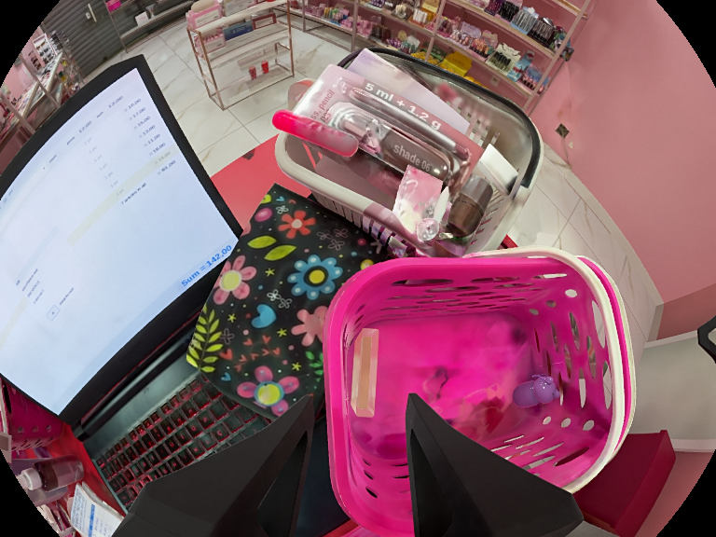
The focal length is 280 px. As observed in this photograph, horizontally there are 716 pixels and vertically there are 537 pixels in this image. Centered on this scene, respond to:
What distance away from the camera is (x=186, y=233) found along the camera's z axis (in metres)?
0.211

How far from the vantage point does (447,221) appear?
196 mm

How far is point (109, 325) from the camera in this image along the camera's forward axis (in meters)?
0.188

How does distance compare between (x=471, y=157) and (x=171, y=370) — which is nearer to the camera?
(x=471, y=157)

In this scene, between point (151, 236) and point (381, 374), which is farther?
point (381, 374)

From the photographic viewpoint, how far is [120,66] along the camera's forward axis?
0.112 metres

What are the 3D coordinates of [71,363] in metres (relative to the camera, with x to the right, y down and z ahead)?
(-0.302, 0.100, 0.165)

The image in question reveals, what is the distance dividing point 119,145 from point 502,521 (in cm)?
27.5

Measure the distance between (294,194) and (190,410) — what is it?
243mm

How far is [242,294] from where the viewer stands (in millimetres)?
223

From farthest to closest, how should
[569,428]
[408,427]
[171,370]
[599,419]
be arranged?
1. [171,370]
2. [569,428]
3. [599,419]
4. [408,427]

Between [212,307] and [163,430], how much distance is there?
155 millimetres

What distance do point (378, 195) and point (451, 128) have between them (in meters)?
0.086

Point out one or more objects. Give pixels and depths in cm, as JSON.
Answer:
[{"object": "small beige package", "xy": [366, 409], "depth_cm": 16.7}, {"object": "pink basket", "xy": [437, 355], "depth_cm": 25.6}]

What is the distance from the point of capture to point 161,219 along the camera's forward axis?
0.191 m

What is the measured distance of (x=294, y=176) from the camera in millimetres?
195

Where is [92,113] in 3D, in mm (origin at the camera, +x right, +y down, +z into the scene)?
(-202, -118, 116)

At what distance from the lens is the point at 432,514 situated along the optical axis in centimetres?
6.2
